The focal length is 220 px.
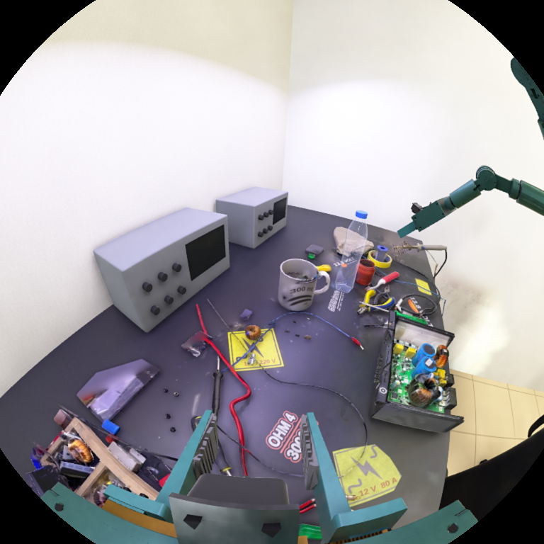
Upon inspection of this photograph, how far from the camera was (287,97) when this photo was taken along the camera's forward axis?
2.905ft

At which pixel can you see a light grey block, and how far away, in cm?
[129,455], 20.1 cm

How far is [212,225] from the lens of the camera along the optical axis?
20.11 inches

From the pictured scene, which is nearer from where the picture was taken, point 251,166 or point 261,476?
point 261,476

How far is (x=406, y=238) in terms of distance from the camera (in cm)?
93.7

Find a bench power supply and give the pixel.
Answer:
[249, 220]

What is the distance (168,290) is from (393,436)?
1.668 ft

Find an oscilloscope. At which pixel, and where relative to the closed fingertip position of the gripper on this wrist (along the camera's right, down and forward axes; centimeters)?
[180,259], offset (-18.8, -12.5, 33.2)

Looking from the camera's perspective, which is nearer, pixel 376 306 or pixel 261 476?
pixel 261 476

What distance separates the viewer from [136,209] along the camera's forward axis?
46.6 cm

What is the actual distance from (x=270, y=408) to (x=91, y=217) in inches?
20.23

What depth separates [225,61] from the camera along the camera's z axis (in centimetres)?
48.6

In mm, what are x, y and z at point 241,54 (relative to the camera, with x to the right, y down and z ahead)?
(-107, -776, 520)

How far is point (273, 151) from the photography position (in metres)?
0.96

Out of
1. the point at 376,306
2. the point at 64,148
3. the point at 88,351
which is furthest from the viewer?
the point at 376,306

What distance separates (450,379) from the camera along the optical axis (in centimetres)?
29.6

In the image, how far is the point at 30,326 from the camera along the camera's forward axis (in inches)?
10.26

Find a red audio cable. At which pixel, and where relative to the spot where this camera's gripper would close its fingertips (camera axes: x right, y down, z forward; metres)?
(232, 410), offset (-0.047, 0.097, 0.154)

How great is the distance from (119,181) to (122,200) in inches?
1.86

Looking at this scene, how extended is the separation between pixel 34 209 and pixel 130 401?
1.299ft

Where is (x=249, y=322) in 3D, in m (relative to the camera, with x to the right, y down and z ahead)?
(-0.047, 0.108, 0.465)

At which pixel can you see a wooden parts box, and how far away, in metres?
(95, 442), 0.173 metres

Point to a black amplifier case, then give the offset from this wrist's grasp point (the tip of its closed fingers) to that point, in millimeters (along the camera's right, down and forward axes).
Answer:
(412, 393), offset (242, 104, 165)
